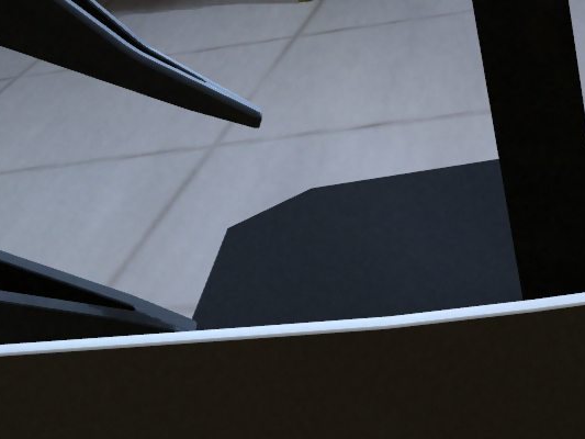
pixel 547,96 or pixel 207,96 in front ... pixel 207,96
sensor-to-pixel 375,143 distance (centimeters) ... 203.9
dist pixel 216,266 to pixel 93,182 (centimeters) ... 105.7
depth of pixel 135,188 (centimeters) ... 207.4
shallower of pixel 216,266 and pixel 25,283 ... pixel 25,283
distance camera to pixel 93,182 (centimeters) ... 213.5
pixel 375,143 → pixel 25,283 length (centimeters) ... 169.2
